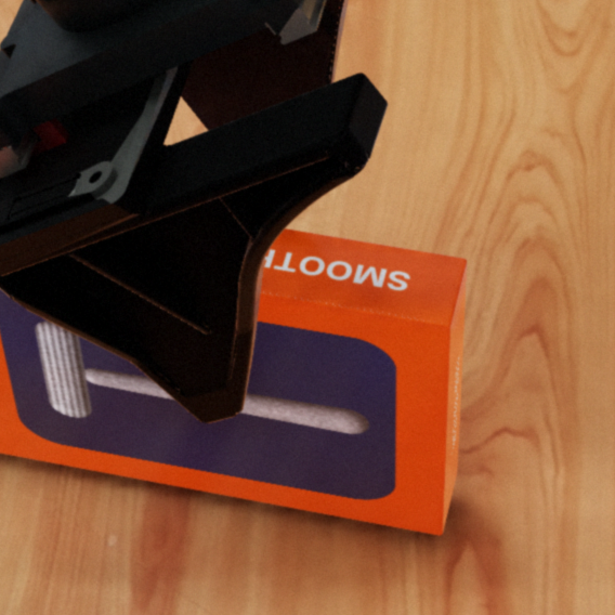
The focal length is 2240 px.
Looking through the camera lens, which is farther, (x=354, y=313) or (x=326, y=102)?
(x=354, y=313)

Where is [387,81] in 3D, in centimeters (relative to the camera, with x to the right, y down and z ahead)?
(2.8, -8.0, 79.5)

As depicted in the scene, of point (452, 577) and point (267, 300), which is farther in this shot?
point (452, 577)

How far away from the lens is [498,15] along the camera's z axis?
0.814 metres

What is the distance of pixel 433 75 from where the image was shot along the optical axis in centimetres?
79.6

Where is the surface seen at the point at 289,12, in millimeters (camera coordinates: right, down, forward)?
(-4, -60, 458)

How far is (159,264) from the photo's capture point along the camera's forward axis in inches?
20.00

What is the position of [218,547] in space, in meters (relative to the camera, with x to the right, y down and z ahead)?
(-0.027, 0.072, 0.675)

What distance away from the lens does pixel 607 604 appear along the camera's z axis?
2.155 ft

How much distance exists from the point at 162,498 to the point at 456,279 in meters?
0.142

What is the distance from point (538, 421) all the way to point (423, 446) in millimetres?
81

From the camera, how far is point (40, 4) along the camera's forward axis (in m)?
0.494

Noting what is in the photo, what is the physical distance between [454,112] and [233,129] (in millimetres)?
321

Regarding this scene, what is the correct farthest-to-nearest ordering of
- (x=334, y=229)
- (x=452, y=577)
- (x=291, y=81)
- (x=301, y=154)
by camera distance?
(x=334, y=229)
(x=452, y=577)
(x=291, y=81)
(x=301, y=154)

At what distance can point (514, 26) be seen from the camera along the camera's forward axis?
810 millimetres

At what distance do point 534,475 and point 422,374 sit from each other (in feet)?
0.324

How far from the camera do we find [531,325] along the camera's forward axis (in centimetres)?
72.3

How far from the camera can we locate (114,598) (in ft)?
2.181

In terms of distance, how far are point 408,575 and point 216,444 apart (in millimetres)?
70

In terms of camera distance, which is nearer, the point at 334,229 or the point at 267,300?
the point at 267,300

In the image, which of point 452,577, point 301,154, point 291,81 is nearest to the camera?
point 301,154

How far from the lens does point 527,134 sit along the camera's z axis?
0.776 meters

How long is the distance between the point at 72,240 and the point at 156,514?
216 mm
